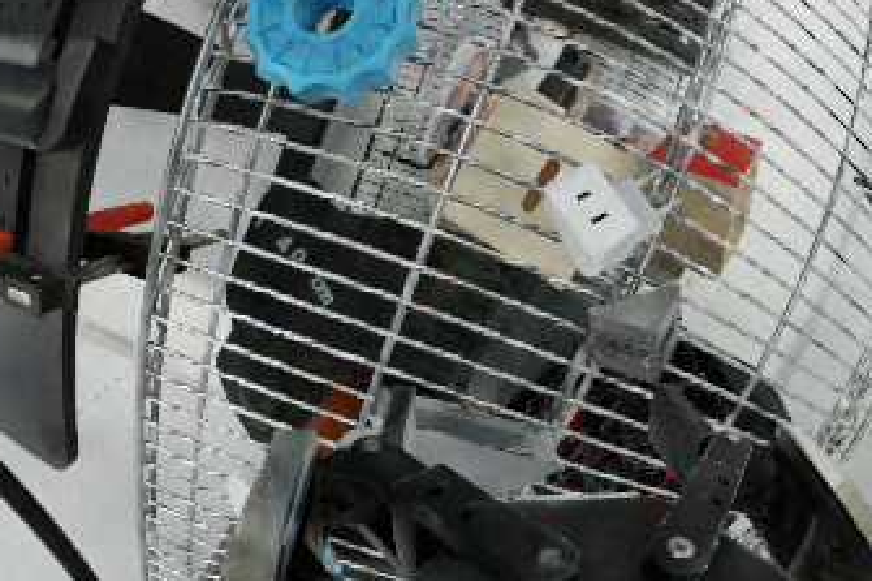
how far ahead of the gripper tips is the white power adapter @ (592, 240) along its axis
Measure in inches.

approx. 1.4 inches

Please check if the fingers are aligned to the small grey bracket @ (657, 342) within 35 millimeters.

no

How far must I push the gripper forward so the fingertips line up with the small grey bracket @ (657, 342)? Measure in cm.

approx. 4.5 centimeters

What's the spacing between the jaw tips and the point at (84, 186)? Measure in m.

approx. 0.250 meters

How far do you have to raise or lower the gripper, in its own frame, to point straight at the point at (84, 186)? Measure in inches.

3.5 inches up

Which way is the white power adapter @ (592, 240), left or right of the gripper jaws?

right

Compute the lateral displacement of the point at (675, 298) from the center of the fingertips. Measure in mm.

83 millimeters to the right

